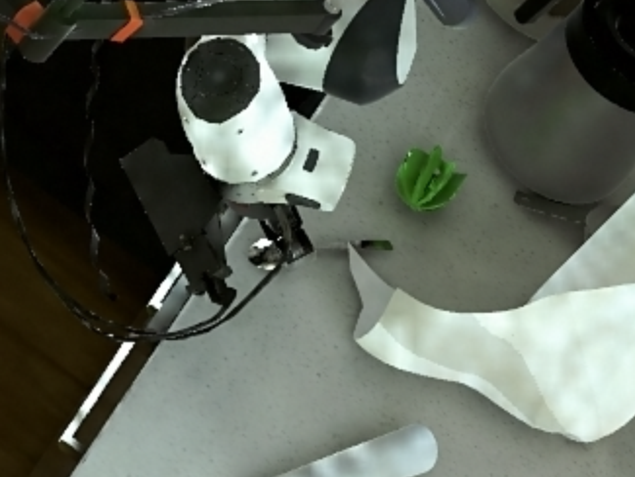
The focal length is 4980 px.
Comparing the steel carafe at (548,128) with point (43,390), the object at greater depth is point (43,390).
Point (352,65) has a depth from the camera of 4.13 m.
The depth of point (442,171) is 4.58 m.
